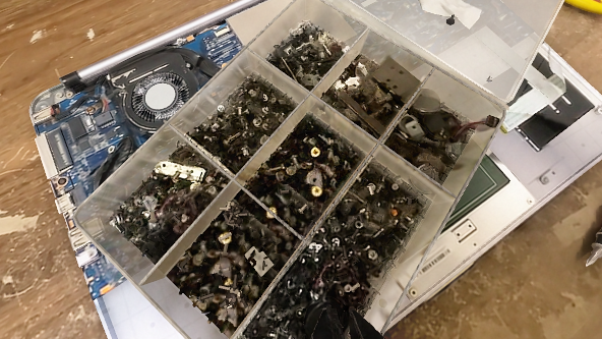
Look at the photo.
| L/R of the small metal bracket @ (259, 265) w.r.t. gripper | left |
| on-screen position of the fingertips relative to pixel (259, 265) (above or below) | below |
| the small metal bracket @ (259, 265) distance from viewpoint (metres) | 0.136 |
